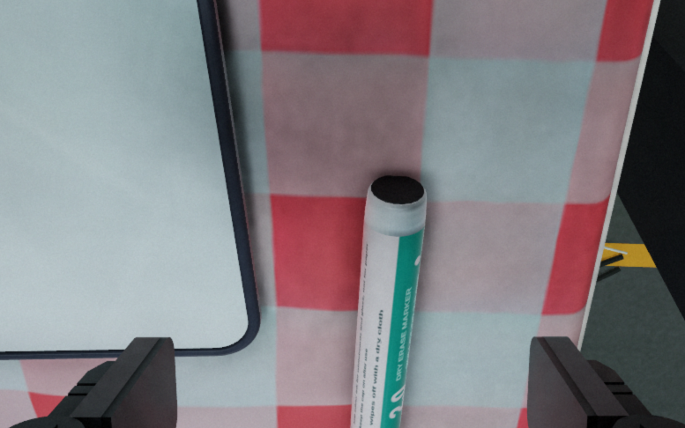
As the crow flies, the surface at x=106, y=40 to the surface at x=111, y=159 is 0.03 meters.
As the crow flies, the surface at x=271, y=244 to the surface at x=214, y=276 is 0.02 meters.
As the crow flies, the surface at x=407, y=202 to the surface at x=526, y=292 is 0.06 meters.
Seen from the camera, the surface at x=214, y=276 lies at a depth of 0.21 meters.
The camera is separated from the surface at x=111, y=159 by 0.19 meters.
